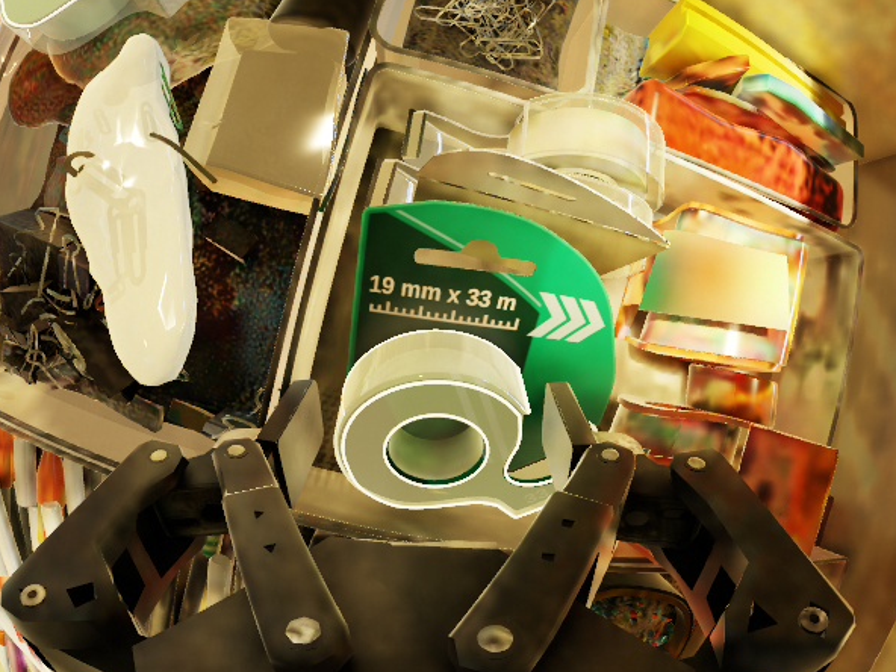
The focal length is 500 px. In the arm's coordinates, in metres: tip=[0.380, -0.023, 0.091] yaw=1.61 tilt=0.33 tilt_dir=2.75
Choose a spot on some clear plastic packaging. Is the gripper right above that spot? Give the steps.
Clear plastic packaging: at (733, 262)
Spot straight below the gripper: (428, 394)
Offset right in the picture ~ 0.102 m
Offset up in the picture ~ 0.044 m
Picture right, in the arm's axes = (cos(yaw), sin(yaw)) = (cos(1.61), sin(1.61)) = (-0.039, 0.999)
Picture up, in the arm's axes = (-sin(yaw), cos(yaw)) = (-0.999, -0.039)
Move = offset right * picture right + offset up * picture up = 0.102 * (-0.039, 0.999) + 0.044 * (-0.999, -0.039) = (-0.048, 0.100) m
Goal = tip + move = (0.380, -0.023) + (-0.048, 0.100) = (0.332, 0.077) m
Length of the move = sqrt((-0.048)**2 + 0.100**2) = 0.111 m
Lined up (within 0.02 m)? 0.111 >= 0.02, so no
